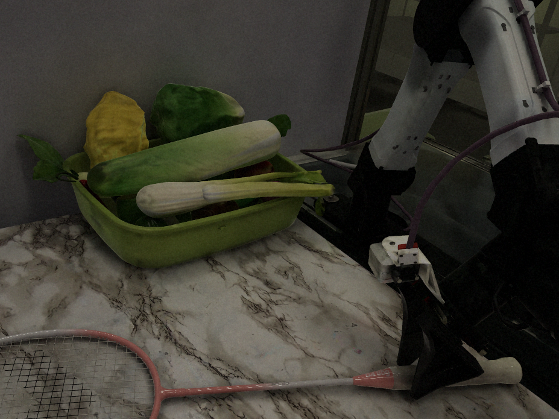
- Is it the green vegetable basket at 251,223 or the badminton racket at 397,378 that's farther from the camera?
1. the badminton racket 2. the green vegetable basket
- 2. the green vegetable basket
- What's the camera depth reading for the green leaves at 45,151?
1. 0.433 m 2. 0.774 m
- 2. 0.774 m
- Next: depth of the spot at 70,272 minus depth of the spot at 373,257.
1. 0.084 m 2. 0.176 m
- 2. 0.176 m
